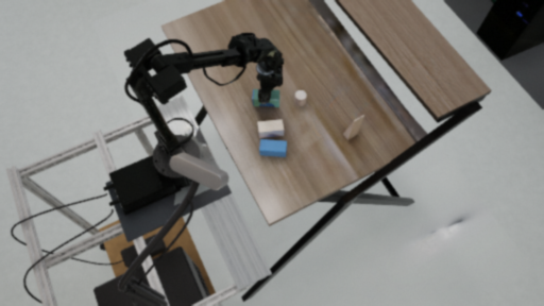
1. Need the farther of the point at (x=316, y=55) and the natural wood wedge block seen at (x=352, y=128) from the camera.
The point at (x=316, y=55).
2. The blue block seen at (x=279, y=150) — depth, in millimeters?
Around 1018mm.
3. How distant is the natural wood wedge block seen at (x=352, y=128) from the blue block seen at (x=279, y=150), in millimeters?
Around 172mm.
